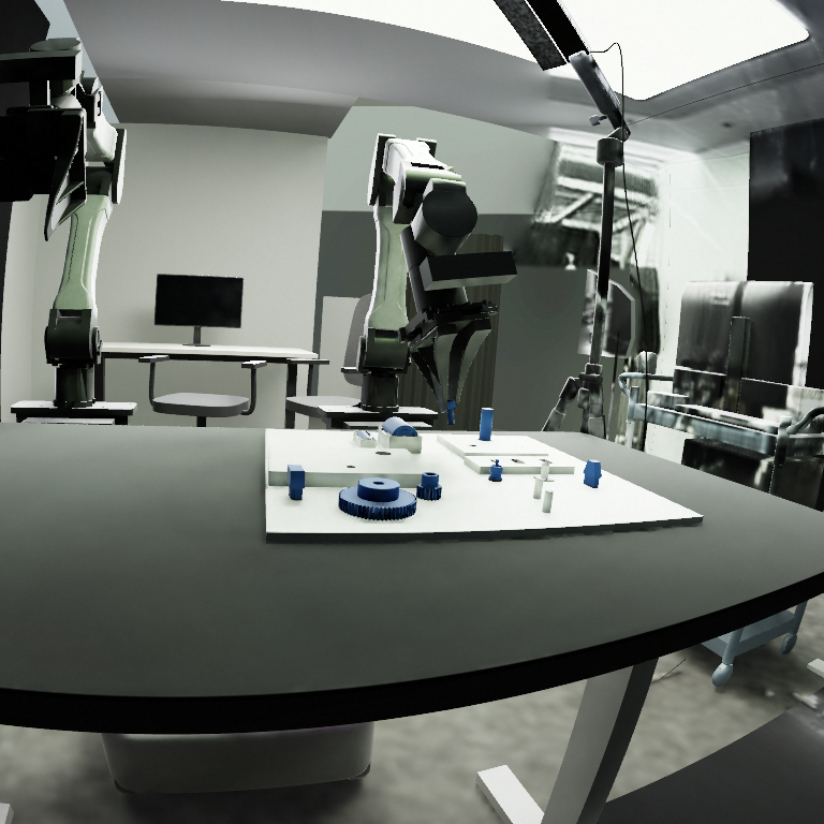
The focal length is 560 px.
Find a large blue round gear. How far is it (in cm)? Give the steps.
Position in the image: (394, 501)
Edge pixels: (339, 495), (417, 502)
Size in the image = √((417 − 339)² + (502 − 495)²) = 78 px
Actual size ≈ 6.1 cm
Distance = focal length × actual size ÷ size in the image = 560 × 6.1 ÷ 78 = 43.8 cm
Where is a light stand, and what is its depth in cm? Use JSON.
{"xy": [558, 24], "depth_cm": 70.7}
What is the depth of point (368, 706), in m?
0.224
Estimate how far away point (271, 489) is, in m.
0.466
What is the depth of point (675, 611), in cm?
28.3
